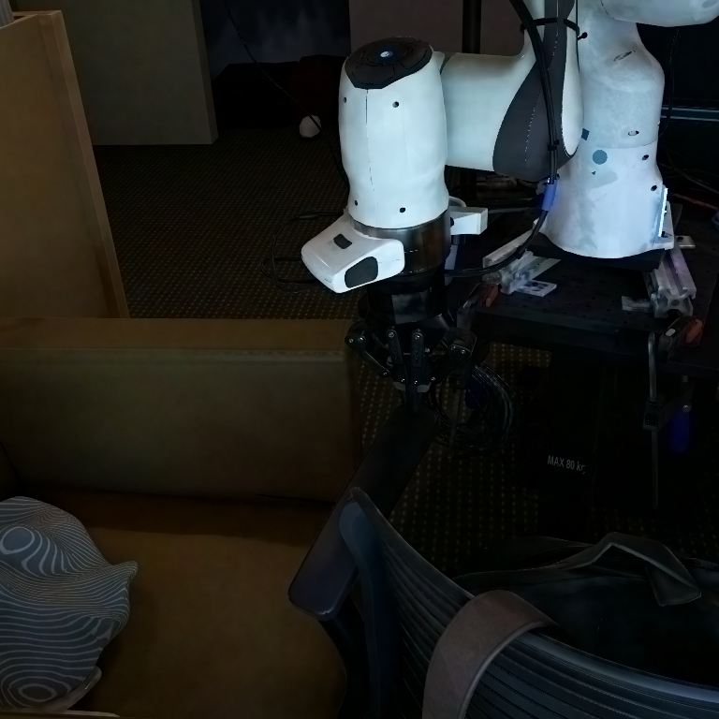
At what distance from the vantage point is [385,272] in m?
0.731

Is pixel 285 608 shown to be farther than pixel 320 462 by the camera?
No

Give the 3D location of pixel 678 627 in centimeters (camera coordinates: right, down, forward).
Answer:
(21.4, 18.0, 58.2)

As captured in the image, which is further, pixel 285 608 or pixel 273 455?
pixel 273 455

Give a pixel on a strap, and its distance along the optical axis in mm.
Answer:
(471,641), 508 mm

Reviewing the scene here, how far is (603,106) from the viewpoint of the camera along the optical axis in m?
1.028

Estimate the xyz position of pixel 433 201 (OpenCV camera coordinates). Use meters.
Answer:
(0.061, -0.130, 0.714)

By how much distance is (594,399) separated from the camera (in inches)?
46.85

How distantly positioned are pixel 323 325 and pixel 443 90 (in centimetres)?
56.2

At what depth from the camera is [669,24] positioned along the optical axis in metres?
0.958

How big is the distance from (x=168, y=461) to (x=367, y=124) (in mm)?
773

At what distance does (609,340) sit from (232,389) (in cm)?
51.4

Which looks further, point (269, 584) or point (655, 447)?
point (269, 584)

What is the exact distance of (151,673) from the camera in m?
1.013

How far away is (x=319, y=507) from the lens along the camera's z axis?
1.313 metres

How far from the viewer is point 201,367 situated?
3.944 feet

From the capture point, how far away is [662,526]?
68.77 inches

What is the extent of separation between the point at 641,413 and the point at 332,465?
79.4cm
